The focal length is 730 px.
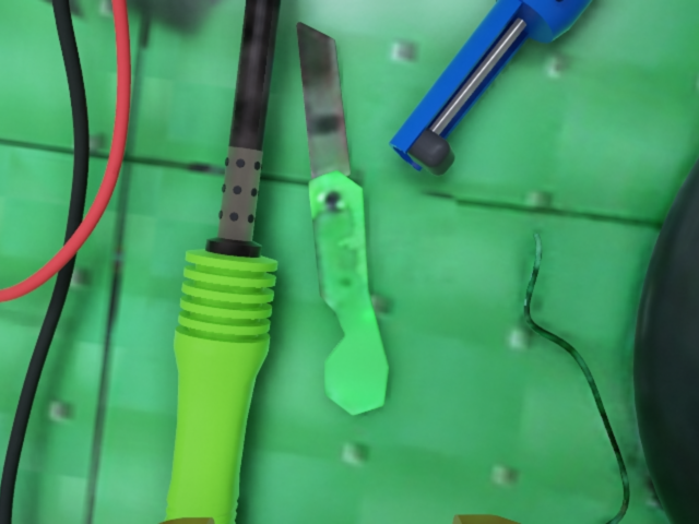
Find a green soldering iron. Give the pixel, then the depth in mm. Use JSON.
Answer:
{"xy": [233, 282], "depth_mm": 194}

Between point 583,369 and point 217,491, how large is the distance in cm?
11.2

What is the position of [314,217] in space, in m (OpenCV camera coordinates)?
(-0.010, -0.013, 0.215)

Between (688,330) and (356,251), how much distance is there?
0.092m

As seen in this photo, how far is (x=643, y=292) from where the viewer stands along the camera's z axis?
8.20 inches

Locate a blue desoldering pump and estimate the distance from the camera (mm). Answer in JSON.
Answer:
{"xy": [445, 99], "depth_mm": 199}

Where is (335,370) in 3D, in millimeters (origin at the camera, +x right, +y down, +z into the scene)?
(-4, 32, 215)

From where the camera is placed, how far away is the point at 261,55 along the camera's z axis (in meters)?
0.197

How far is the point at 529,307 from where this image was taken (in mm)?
216

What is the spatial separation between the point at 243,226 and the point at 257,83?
0.039m

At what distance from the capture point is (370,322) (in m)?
0.215

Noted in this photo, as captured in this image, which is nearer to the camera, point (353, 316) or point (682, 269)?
point (682, 269)

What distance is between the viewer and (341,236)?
0.214 metres

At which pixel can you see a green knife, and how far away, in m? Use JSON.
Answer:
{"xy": [332, 217], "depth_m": 0.214}

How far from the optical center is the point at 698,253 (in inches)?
7.43

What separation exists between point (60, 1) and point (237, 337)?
9.5cm

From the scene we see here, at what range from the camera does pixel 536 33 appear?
20.8 cm

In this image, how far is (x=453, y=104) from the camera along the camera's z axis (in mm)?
205

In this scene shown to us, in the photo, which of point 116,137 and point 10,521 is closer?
point 116,137

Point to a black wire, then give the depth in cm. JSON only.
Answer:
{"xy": [613, 441], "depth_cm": 21.6}
